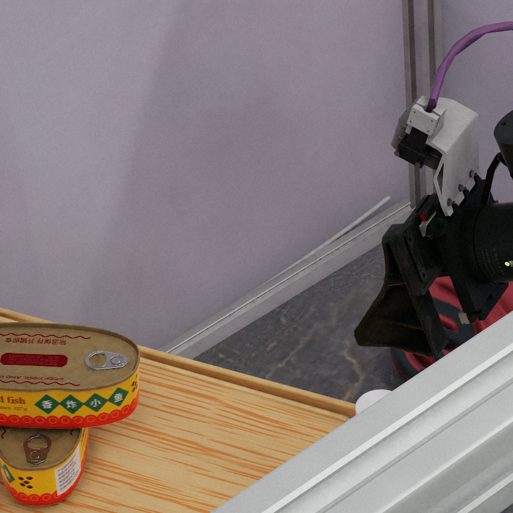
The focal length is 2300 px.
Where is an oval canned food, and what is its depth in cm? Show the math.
Location: (44, 381)
Opposite edges: (70, 323), (70, 428)
Span in pixels = 428 − 323 = 105 px
True span ≈ 8.1 cm
Distance = focal length × true span ÷ span in pixels = 2300 × 8.1 ÷ 105 = 177.4 cm
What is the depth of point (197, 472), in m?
1.72
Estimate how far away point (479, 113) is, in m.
2.36
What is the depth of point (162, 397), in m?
1.78
